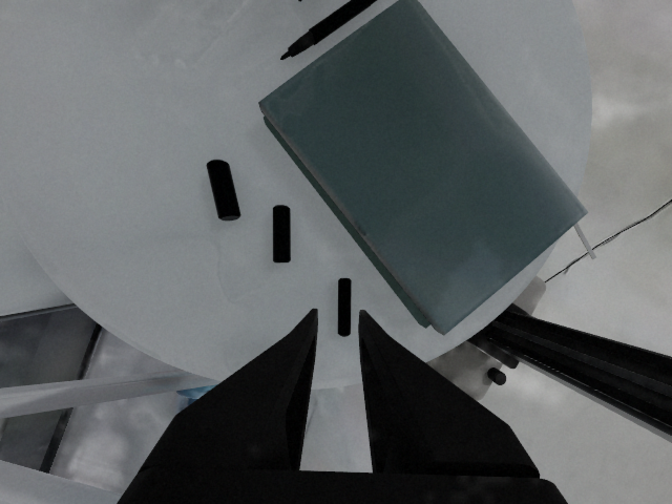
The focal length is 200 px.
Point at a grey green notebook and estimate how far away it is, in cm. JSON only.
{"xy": [411, 111], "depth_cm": 14.5}
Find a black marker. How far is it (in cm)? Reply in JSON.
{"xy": [329, 23], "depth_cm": 15.7}
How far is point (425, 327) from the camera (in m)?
0.157
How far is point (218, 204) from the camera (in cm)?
14.2
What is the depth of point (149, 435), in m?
0.597
